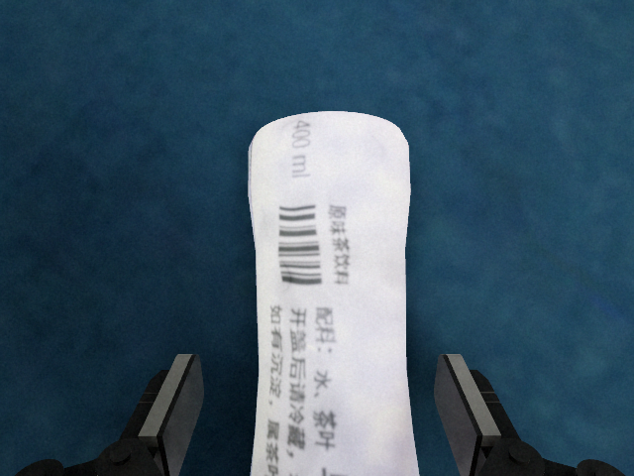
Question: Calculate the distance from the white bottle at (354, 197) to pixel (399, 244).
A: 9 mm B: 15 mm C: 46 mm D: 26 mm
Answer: D

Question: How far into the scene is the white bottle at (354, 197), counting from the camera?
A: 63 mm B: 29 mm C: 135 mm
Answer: C

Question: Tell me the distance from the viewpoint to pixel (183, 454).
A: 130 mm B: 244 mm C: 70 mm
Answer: A

